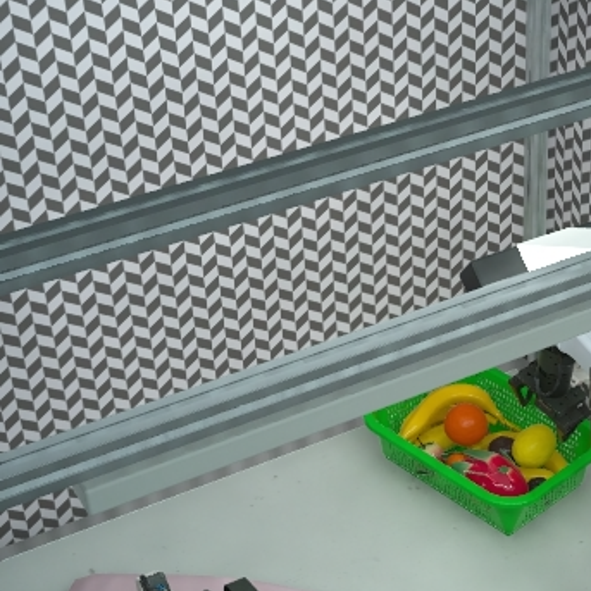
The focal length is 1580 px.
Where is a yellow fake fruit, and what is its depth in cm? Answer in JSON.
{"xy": [526, 448], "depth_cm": 258.5}
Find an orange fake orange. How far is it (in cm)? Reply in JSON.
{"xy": [469, 428], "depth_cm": 262.5}
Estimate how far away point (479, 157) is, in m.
2.663
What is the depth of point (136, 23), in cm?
220.9
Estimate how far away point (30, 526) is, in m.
2.561
